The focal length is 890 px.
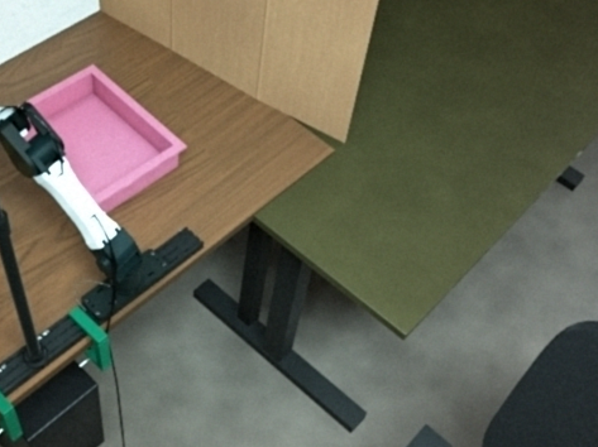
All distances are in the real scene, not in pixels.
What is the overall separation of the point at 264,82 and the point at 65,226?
2.108ft

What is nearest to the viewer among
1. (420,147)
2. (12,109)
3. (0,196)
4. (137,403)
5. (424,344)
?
(12,109)

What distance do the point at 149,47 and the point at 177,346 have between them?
916 millimetres

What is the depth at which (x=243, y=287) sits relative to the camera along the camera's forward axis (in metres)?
2.622

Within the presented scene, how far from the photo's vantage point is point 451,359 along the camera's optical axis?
9.254 feet

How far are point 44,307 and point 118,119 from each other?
0.573 meters

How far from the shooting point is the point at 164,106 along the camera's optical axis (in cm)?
230.1

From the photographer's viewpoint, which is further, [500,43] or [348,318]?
[348,318]

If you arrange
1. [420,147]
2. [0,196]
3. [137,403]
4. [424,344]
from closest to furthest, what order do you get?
[0,196] → [420,147] → [137,403] → [424,344]

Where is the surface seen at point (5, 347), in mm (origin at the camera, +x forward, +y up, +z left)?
(1839, -262, 615)

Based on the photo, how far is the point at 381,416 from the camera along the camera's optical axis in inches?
105.32

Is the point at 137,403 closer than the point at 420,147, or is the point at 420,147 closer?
the point at 420,147

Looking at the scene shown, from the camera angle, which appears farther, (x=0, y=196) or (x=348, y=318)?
(x=348, y=318)

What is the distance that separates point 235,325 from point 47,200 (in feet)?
2.846

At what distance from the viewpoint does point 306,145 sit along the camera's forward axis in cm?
228.1

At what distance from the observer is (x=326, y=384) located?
2673 mm

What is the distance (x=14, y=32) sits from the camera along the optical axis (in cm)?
228.8

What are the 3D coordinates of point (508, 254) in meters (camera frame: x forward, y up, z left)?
(3.093, -0.104, -0.714)

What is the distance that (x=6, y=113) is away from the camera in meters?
1.732

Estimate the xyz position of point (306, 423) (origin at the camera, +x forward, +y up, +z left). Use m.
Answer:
(2.629, -0.584, -0.021)

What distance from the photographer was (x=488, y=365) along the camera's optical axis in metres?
2.825

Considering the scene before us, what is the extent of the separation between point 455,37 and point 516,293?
903mm

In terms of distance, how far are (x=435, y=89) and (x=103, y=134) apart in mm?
925
